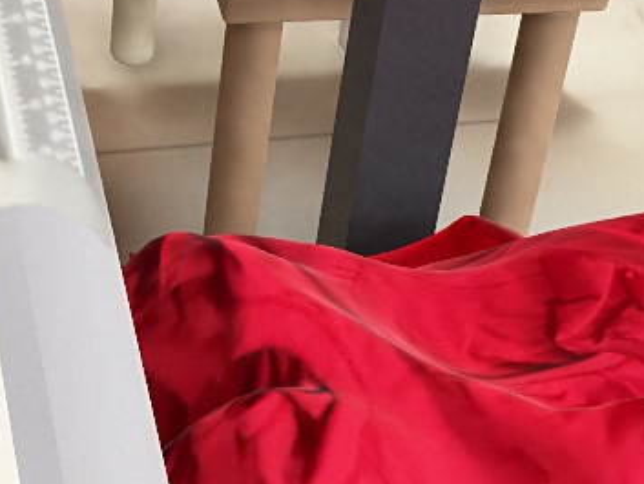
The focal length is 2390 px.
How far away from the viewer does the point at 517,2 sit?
156.3cm

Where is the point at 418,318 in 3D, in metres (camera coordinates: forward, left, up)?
(1.078, -0.044, -0.035)

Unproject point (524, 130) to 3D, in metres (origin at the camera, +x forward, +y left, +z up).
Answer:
(1.656, -0.140, 0.077)

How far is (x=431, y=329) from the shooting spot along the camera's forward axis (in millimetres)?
1075

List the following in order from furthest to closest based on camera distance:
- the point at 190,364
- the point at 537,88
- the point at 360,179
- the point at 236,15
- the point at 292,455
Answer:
the point at 537,88 → the point at 236,15 → the point at 360,179 → the point at 190,364 → the point at 292,455

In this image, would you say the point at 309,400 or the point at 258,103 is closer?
the point at 309,400

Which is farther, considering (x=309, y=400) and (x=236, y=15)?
(x=236, y=15)

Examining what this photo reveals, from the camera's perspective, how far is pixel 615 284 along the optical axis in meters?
1.09

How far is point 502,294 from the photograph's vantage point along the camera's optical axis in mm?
1100

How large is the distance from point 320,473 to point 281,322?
0.389ft

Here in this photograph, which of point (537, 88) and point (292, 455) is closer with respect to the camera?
point (292, 455)

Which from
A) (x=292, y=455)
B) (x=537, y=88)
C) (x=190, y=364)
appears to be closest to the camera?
(x=292, y=455)

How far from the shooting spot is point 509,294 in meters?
1.10

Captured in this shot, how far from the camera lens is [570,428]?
93.2 centimetres

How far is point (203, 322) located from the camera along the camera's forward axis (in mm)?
1000

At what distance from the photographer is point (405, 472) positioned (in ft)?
2.97

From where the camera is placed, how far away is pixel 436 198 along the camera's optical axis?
1.35 meters

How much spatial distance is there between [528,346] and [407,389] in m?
0.11

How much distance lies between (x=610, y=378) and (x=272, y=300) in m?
0.15

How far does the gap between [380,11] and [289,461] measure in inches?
16.71

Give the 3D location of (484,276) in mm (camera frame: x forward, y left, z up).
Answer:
(1114, -76, -16)

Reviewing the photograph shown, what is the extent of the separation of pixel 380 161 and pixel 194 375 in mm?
355

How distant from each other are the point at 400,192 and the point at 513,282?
23.8 cm
